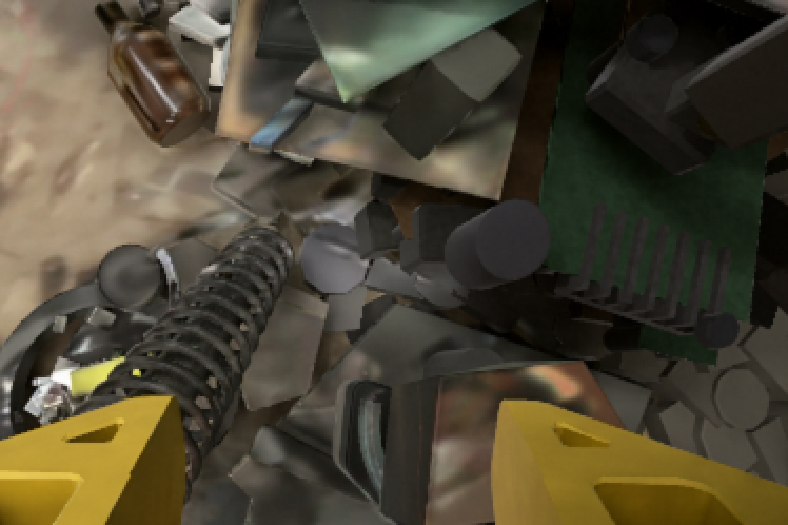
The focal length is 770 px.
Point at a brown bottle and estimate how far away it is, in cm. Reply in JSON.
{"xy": [142, 81], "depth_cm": 29.5}
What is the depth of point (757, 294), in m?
0.312
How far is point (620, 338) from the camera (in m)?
0.284
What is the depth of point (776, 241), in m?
0.309
